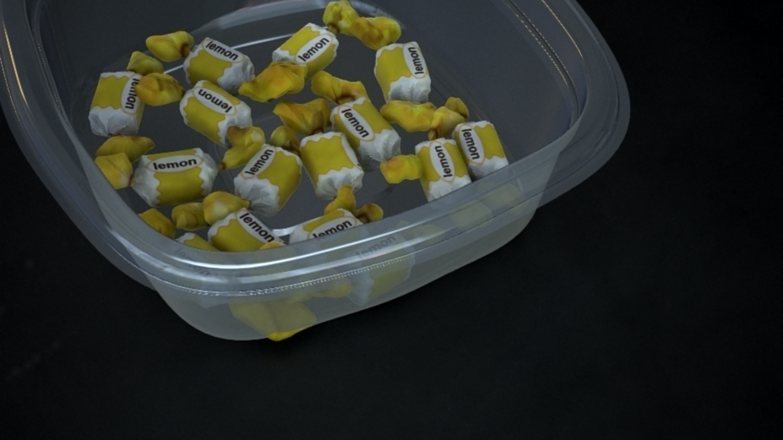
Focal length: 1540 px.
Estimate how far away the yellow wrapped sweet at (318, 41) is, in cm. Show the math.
Real size: about 1.5 cm
Opposite edges: (305, 26), (334, 59)
Size in pixels = sqrt((334 - 305)^2 + (59 - 26)^2) = 44 px
Depth = focal length * real size / size in pixels = 1540 * 1.5 / 44 = 52.5 cm
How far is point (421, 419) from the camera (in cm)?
43.6
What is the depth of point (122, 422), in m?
0.432
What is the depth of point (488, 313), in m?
0.462
